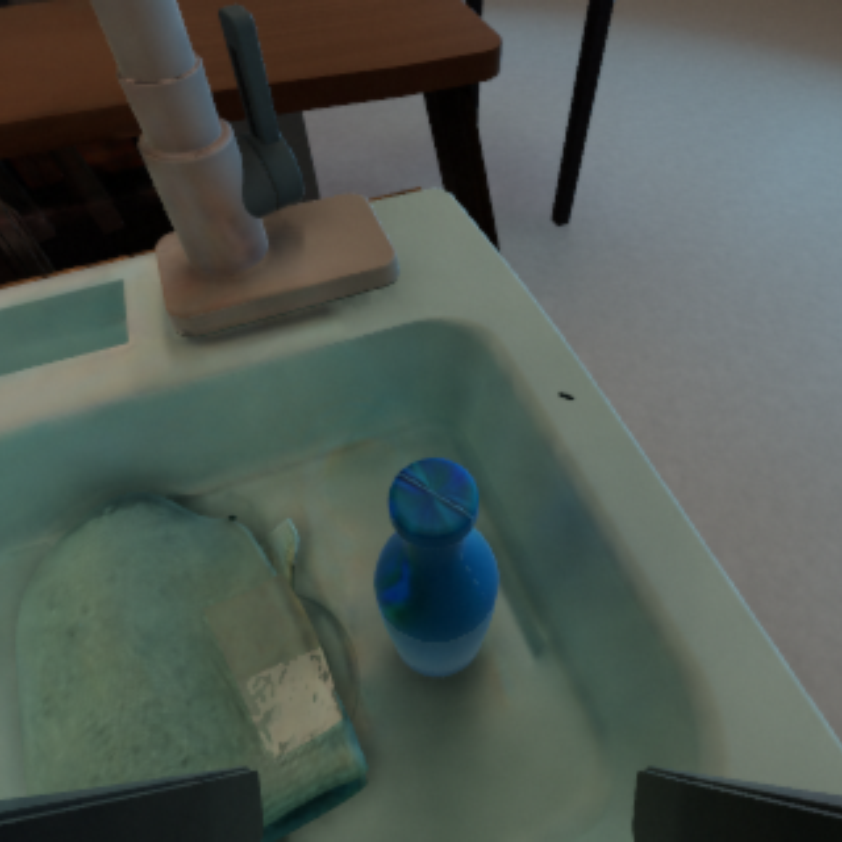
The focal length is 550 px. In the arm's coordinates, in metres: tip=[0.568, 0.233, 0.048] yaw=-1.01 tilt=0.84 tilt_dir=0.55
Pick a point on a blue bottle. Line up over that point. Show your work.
Blue bottle: pixel (411, 580)
Going straight down, the gripper lands at: (448, 802)
Offset right in the picture ≈ -0.009 m
Offset up in the picture ≈ 0.041 m
Picture right, in the arm's axes = (cos(yaw), sin(yaw)) = (cos(-1.01), sin(-1.01)) = (0.532, -0.847)
Picture up, in the arm's axes = (-sin(yaw), cos(yaw)) = (0.847, 0.532)
Move = offset right · picture right + offset up · picture up = -0.009 · (0.532, -0.847) + 0.041 · (0.847, 0.532) = (0.030, 0.029) m
New position = tip + move = (0.568, 0.233) + (0.030, 0.029) = (0.598, 0.262) m
Length of the move = √(0.030² + 0.029²) = 0.042 m
Lined up to begin with (within 0.02 m)? 0.042 ≥ 0.02, so no
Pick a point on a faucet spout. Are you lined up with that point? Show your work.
Faucet spout: pixel (198, 193)
Going straight down, the gripper lands at: (448, 802)
Offset right in the picture ≈ -0.077 m
Offset up in the picture ≈ 0.150 m
Picture right, in the arm's axes = (cos(yaw), sin(yaw)) = (cos(-1.01), sin(-1.01)) = (0.532, -0.847)
Picture up, in the arm's axes = (-sin(yaw), cos(yaw)) = (0.847, 0.532)
Move = offset right · picture right + offset up · picture up = -0.077 · (0.532, -0.847) + 0.150 · (0.847, 0.532) = (0.086, 0.145) m
New position = tip + move = (0.568, 0.233) + (0.086, 0.145) = (0.654, 0.378) m
Length of the move = √(0.086² + 0.145²) = 0.169 m
Lined up (within 0.02 m)? 0.169 ≥ 0.02, so no
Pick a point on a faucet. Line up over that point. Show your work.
Faucet: pixel (311, 261)
Going straight down, the gripper lands at: (448, 802)
Offset right in the picture ≈ -0.051 m
Offset up in the picture ≈ 0.158 m
Picture right, in the arm's axes = (cos(yaw), sin(yaw)) = (cos(-1.01), sin(-1.01)) = (0.532, -0.847)
Picture up, in the arm's axes = (-sin(yaw), cos(yaw)) = (0.847, 0.532)
Move = offset right · picture right + offset up · picture up = -0.051 · (0.532, -0.847) + 0.158 · (0.847, 0.532) = (0.107, 0.127) m
New position = tip + move = (0.568, 0.233) + (0.107, 0.127) = (0.675, 0.360) m
Length of the move = √(0.107² + 0.127²) = 0.166 m
Lined up to begin with (within 0.02 m)? 0.166 ≥ 0.02, so no
